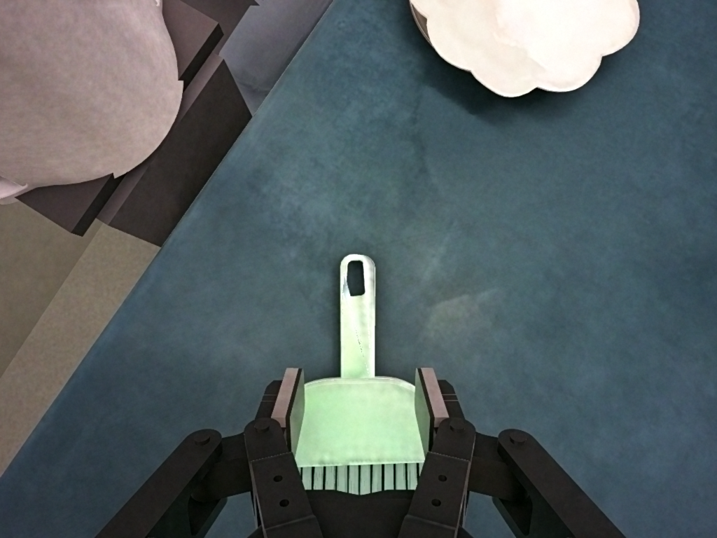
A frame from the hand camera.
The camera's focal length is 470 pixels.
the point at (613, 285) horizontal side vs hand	right
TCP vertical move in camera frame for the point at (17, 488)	down
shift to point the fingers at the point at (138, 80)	5.1in left / 5.2in up
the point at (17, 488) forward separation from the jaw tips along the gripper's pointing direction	2.4in
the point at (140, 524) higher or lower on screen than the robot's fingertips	lower
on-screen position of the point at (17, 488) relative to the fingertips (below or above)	below
